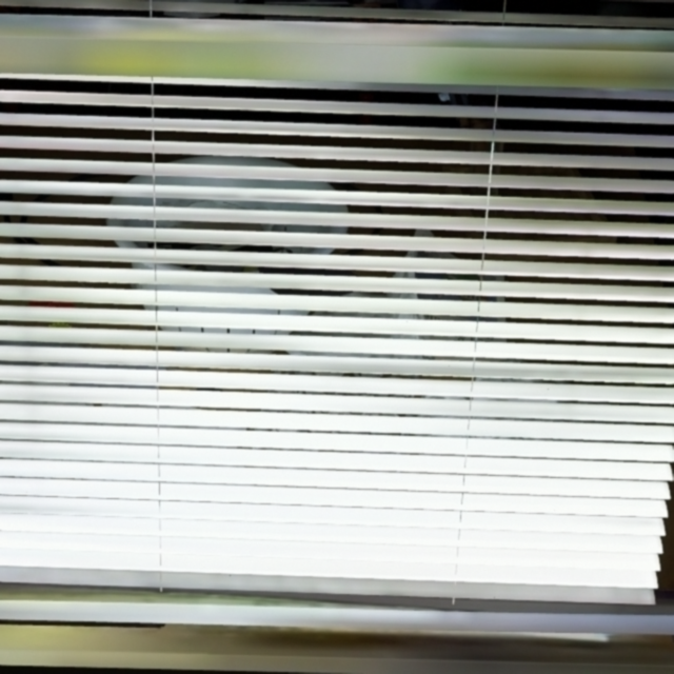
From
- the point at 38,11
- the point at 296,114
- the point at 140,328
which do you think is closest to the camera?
the point at 140,328

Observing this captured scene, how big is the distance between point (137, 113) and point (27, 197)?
5.059ft

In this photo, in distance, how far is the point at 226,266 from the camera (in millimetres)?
2173

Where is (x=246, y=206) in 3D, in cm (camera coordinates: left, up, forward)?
(10.4, 15.0, 238.1)

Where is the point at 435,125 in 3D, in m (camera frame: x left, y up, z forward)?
(-0.140, 0.301, 2.937)

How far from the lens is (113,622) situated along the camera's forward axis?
198.9 cm

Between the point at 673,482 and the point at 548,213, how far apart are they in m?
0.541

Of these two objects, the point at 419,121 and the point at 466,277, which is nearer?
the point at 466,277

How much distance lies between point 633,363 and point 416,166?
1.635ft

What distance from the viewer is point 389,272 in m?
2.466

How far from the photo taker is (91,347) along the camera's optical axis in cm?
231.5

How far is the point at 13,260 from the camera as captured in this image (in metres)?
2.464

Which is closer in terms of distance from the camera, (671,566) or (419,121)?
(671,566)

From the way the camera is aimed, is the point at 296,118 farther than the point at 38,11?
Yes

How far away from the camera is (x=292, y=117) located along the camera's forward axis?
4120mm

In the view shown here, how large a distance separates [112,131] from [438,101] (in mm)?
480

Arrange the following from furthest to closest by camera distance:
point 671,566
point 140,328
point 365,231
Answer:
point 365,231 > point 140,328 > point 671,566

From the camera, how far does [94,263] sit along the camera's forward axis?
8.082 ft

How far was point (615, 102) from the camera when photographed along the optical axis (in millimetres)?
3351

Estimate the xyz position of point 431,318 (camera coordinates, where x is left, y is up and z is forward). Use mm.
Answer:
(-105, 21, 2302)

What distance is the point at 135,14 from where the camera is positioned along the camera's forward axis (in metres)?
2.794

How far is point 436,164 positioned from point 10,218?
1.841ft

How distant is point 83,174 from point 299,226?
1.304ft
